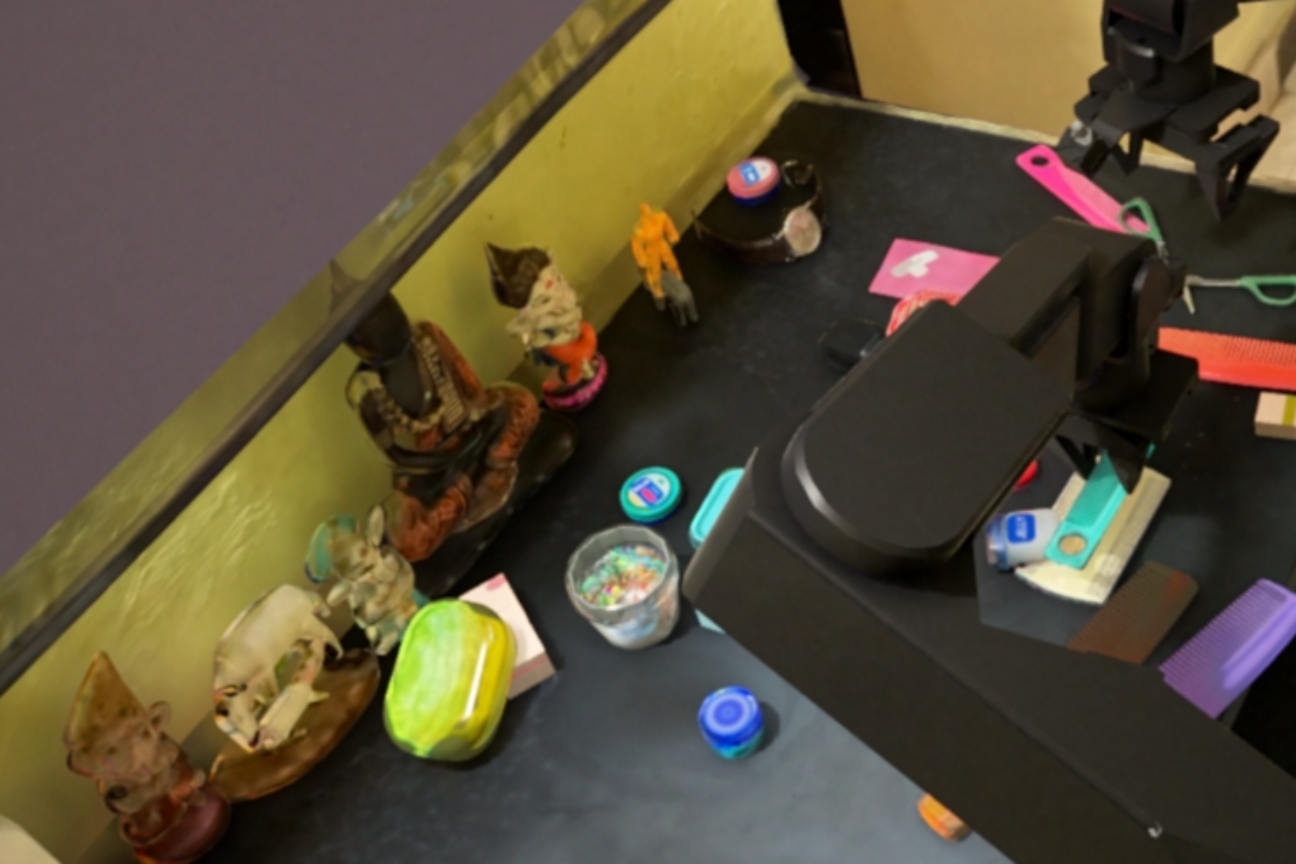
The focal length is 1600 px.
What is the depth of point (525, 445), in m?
1.227
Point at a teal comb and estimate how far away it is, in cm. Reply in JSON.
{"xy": [1109, 494], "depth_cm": 103.1}
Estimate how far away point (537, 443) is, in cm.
122.5
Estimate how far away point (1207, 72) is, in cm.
107.6
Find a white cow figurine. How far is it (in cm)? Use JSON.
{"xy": [270, 747], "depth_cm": 104.5}
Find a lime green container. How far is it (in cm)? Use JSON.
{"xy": [438, 644], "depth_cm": 105.3}
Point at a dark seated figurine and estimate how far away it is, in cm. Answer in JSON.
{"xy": [464, 467], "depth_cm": 115.5}
